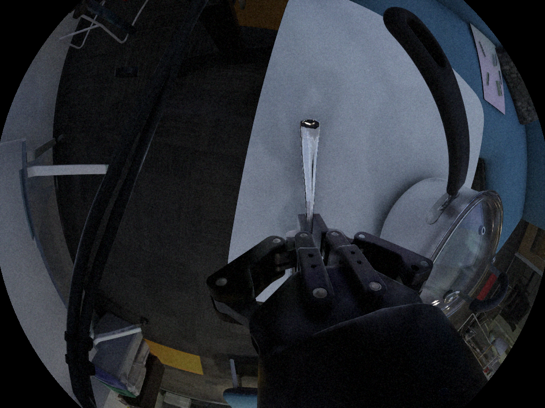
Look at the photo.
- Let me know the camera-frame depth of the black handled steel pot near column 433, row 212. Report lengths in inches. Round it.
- Looks like 5 inches.
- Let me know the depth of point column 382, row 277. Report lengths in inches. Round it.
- Looks like 3 inches.
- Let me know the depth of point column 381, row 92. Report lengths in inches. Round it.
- Looks like 6 inches.
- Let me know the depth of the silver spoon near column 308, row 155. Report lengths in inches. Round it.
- Looks like 6 inches.
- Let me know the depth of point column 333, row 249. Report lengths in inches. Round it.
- Looks like 4 inches.
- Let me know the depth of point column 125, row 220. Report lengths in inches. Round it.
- Looks like 34 inches.
